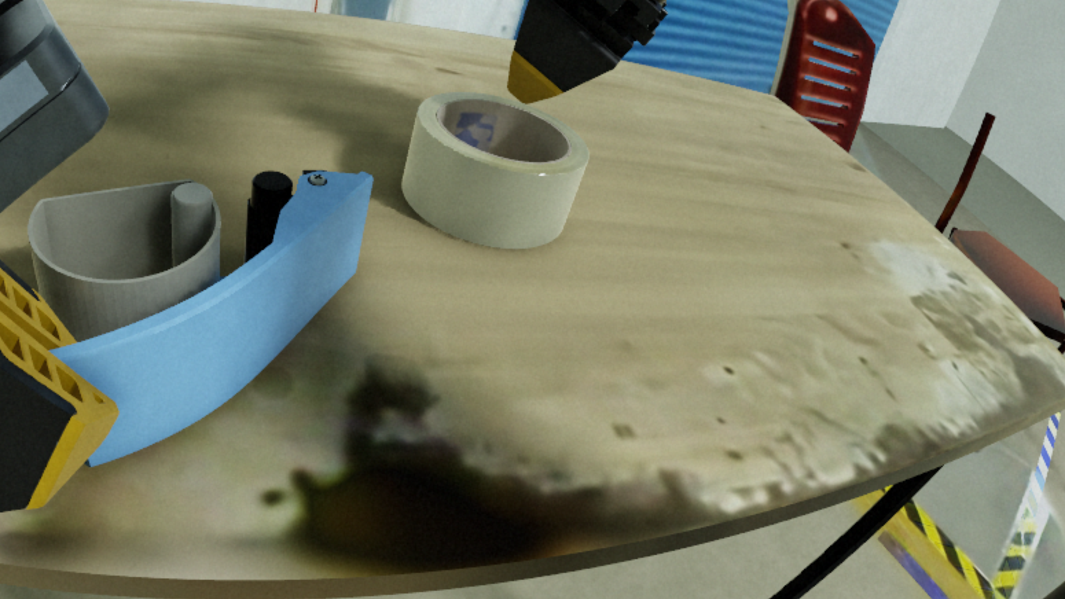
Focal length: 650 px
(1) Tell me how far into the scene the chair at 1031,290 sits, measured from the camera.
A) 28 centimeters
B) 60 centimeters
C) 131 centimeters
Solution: C
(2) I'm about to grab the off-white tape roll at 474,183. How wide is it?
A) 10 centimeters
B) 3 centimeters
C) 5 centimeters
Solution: A
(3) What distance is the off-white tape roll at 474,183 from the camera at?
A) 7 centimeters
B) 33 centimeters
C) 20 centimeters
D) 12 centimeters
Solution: B
